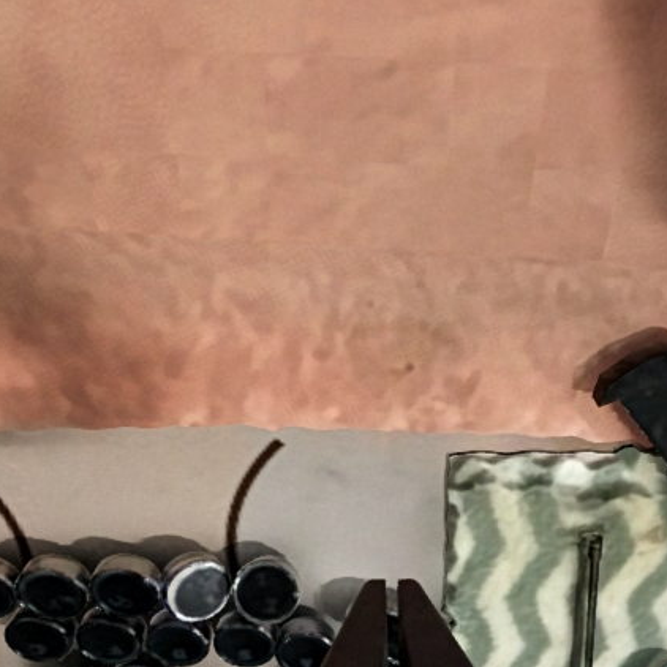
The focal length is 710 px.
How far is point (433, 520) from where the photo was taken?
0.554 ft

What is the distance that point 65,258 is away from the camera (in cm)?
14.5

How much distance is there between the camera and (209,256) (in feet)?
0.473

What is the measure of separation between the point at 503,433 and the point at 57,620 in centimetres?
12.1

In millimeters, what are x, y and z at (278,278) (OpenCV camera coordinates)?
(-10, -8, 145)

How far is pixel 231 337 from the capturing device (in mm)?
150

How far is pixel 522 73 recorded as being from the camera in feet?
0.427

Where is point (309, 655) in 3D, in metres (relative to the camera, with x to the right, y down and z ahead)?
(-0.007, 0.086, 0.175)

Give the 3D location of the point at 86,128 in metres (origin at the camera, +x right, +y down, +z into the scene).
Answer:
(-0.042, -0.032, 0.137)

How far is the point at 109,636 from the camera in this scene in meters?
0.174

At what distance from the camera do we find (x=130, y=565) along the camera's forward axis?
0.166 meters

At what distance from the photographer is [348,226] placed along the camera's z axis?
0.141 meters

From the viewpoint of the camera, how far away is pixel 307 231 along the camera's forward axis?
0.141 meters
